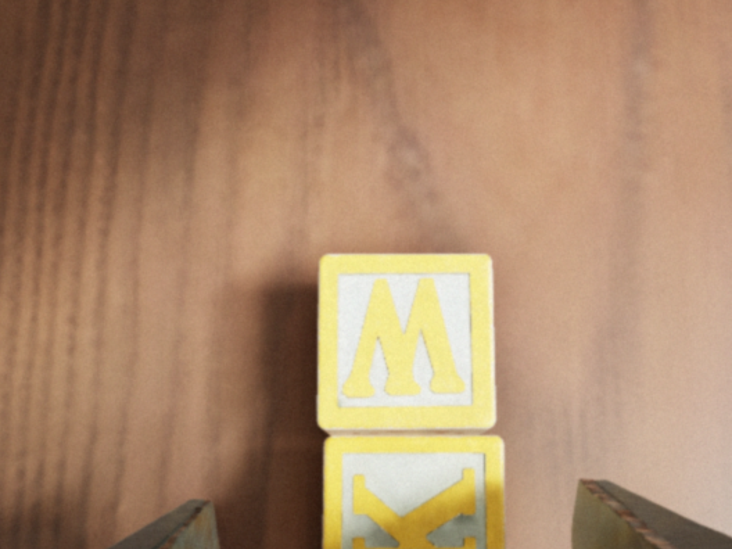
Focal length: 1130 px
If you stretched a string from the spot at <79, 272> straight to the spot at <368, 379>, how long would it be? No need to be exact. 7 centimeters
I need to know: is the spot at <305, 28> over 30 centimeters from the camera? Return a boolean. false
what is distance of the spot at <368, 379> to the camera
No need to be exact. 19 centimeters
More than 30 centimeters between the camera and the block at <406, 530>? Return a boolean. false
